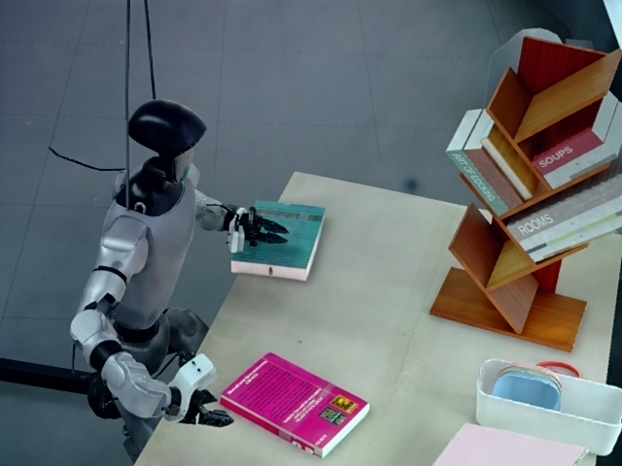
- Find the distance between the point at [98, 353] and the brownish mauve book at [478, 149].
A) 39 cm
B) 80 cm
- B
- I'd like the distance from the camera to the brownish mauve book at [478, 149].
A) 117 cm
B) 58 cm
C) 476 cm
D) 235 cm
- D
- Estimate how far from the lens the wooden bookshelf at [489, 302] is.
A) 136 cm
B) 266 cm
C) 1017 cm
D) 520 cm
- B
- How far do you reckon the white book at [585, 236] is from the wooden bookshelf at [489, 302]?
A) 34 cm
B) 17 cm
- A
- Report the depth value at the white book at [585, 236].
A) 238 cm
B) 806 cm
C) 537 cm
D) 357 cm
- A
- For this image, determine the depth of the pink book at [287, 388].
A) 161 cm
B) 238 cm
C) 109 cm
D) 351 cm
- B
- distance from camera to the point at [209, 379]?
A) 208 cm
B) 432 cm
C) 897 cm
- A
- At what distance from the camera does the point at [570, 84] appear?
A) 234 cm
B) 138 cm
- A
